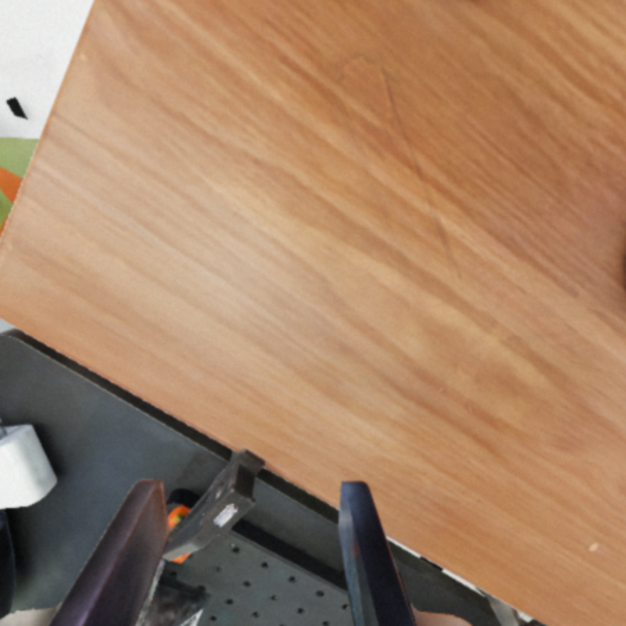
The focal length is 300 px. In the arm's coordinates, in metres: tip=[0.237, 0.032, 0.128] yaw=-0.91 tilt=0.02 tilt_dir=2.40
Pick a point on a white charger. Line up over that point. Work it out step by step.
White charger: at (3, 460)
Spot straight below the gripper: (273, 363)
Offset right in the image ≈ -0.169 m
Offset up in the image ≈ -0.066 m
Image right, in the arm's axes = (cos(yaw), sin(yaw)) = (cos(-0.91), sin(-0.91)) = (0.614, -0.790)
Image up, in the arm's axes = (-sin(yaw), cos(yaw)) = (0.790, 0.614)
Move = offset right × image right + offset up × image up = -0.169 × (0.614, -0.790) + (-0.066) × (0.790, 0.614) = (-0.156, 0.093) m
Goal = tip + move = (0.237, 0.032) + (-0.156, 0.093) = (0.081, 0.125) m
Distance to move = √((-0.156)² + 0.093²) = 0.182 m
Lined up before moving (within 0.02 m)? 0.182 ≥ 0.02, so no
